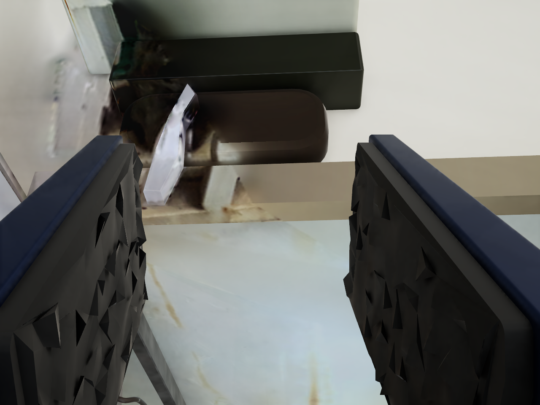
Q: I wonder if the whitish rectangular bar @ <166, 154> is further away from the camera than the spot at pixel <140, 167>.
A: Yes.
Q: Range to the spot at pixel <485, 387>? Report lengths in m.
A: 0.042 metres.
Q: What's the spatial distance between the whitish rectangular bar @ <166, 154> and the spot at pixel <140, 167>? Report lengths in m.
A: 0.458 metres.
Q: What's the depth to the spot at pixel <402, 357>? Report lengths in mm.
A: 63 millimetres.
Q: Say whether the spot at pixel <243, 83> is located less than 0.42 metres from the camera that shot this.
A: No.
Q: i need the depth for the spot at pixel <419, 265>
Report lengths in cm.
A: 5.4 centimetres.
